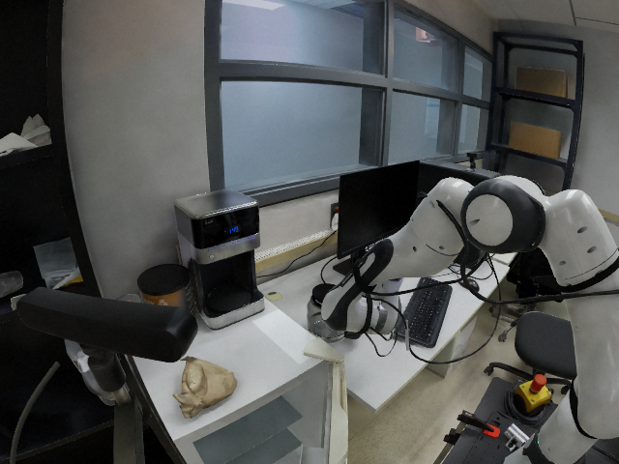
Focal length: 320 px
what is distance of the cream-white narrow panel located at [333, 434] to the camera
Use a full sentence.
From the lens, the cream-white narrow panel located at [333, 434] is about 22.9 inches away.
Check whether the crumpled brown paper located at [215, 388] lies at a greater depth than the coffee machine located at [227, 276]. Answer yes or no.
No.
How far away does point [213, 87] sit from the point where this was shot? Use a full sentence.
From the viewpoint of this photo, point [213, 87] is 38.1 inches away.
What's the camera depth reading for point [137, 32]? Use a full sentence.
Along the camera's viewing axis, point [137, 32] is 26.1 inches out.
Say the depth of point [615, 329]. Use a full sentence.
In camera coordinates, point [615, 329] has a depth of 10.3 inches.
How much distance separates the camera from point [174, 123]? Use a full sentence.
In this image, the depth of point [174, 123] is roughly 33.1 inches.
